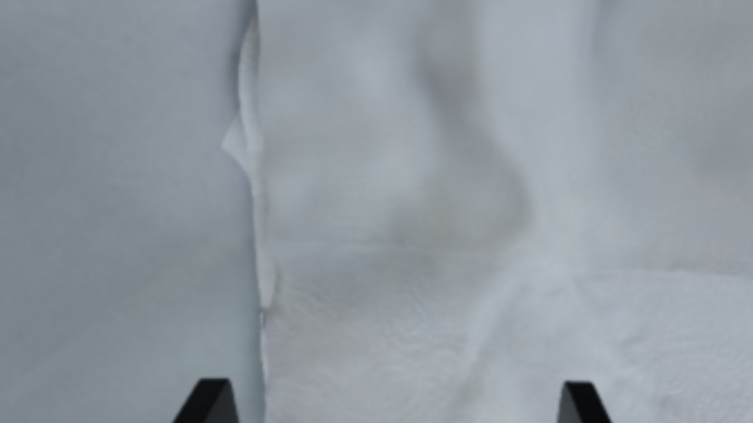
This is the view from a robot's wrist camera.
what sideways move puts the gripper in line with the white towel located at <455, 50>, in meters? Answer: Right: 0.017 m
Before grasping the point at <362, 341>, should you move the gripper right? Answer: No
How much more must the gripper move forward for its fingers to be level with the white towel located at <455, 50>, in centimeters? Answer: 5.0 cm
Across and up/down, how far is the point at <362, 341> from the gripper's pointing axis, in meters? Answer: Left: 0.016 m, then down: 0.020 m
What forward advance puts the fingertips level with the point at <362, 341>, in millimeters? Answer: 42 mm
